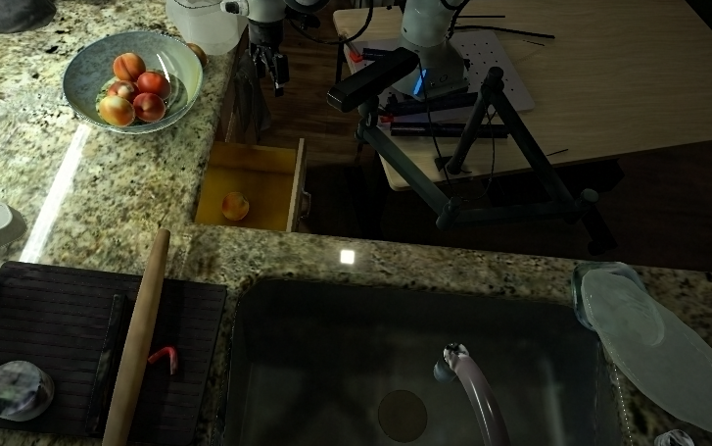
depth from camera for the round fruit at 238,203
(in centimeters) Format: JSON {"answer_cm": 117.3}
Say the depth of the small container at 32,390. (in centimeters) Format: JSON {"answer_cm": 75.2}
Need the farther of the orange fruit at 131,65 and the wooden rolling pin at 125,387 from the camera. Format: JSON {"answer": "orange fruit"}
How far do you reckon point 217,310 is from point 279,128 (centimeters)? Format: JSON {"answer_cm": 156.6}
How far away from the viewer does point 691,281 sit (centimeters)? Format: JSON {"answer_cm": 107.3}
